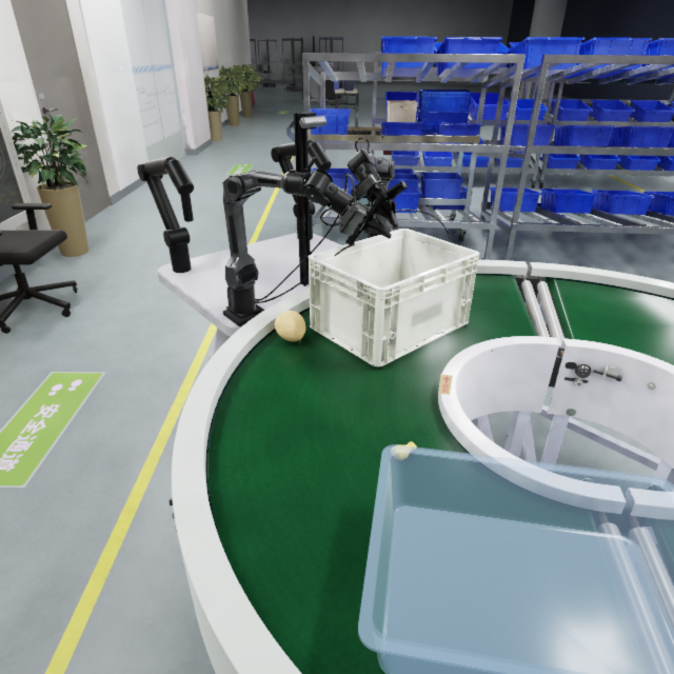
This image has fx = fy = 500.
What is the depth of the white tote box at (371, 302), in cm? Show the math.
True size ≈ 48.8 cm
Opposite edges: (310, 320), (475, 273)
Size in the image = sqrt((475 - 310)^2 + (320 - 273)^2) = 172 px
Depth = focal length * true size / size in the image = 500 * 48.8 / 172 = 141.9 cm
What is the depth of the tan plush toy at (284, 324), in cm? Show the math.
True size ≈ 8.6 cm
Opposite edges: (274, 323), (305, 328)
Size in the image = sqrt((305 - 274)^2 + (328 - 323)^2) = 31 px
Depth = focal length * true size / size in the image = 500 * 8.6 / 31 = 138.7 cm
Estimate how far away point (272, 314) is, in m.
1.486
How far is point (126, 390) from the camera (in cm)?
257.4
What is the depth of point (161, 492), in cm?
198.3
